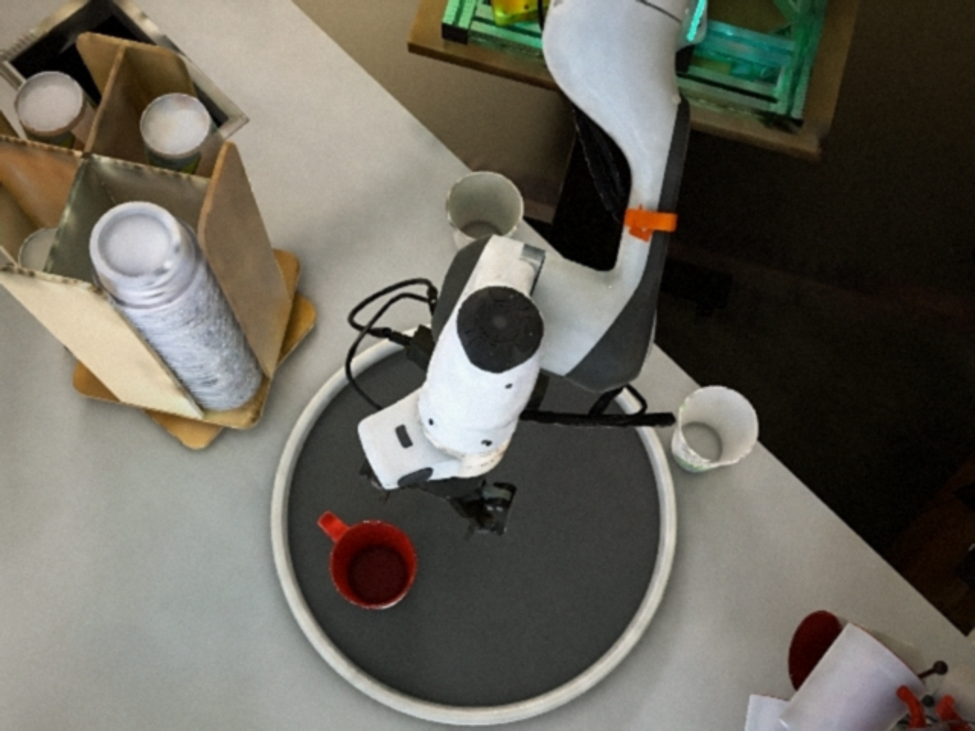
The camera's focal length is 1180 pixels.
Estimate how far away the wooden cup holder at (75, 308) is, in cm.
102.2
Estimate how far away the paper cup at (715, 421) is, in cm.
132.4
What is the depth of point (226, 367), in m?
1.214
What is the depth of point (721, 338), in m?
2.355
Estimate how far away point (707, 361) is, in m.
2.340
